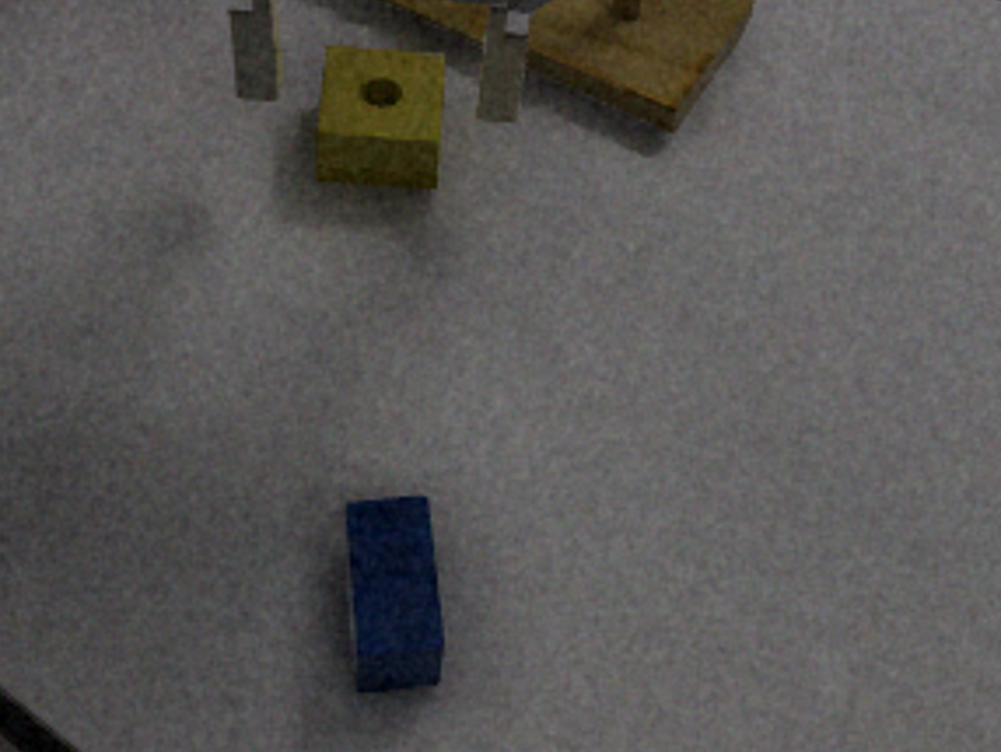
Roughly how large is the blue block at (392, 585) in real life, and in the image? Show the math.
True size ≈ 6.6 cm
Endpoints: (385, 497), (401, 688)
Size in the image = √((401 − 385)² + (688 − 497)²) = 192 px
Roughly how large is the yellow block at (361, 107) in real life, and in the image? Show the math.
True size ≈ 4.9 cm
Endpoints: (319, 105), (440, 113)
Size in the image = √((440 − 319)² + (113 − 105)²) = 121 px
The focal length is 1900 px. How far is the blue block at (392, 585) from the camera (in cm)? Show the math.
Depth = focal length × true size / size in the image = 1900 × 6.6 / 192 = 65.3 cm
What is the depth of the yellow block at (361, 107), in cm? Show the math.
Depth = focal length × true size / size in the image = 1900 × 4.9 / 121 = 76.9 cm
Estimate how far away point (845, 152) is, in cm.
85.8
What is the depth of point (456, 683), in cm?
65.8
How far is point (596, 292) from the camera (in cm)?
78.1
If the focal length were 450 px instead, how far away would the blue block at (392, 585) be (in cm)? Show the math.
Depth = focal length × true size / size in the image = 450 × 6.6 / 192 = 15.5 cm
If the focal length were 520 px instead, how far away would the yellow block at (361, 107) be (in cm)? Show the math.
Depth = focal length × true size / size in the image = 520 × 4.9 / 121 = 21.1 cm
